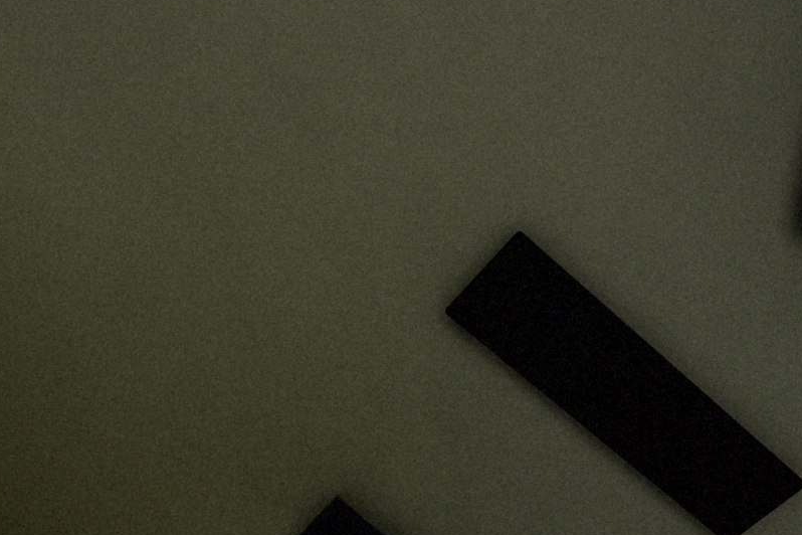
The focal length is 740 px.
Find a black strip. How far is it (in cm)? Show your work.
Position in the image: (519, 297)
Opposite edges: (593, 434), (662, 356)
Size in pixels = √((662 − 593)² + (434 − 356)²) = 104 px
True size ≈ 1.5 cm
Distance from the camera = focal length × true size / size in pixels = 740 × 1.5 / 104 = 10.7 cm
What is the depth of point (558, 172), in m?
0.09
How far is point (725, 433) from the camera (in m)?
0.11
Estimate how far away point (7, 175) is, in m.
0.10
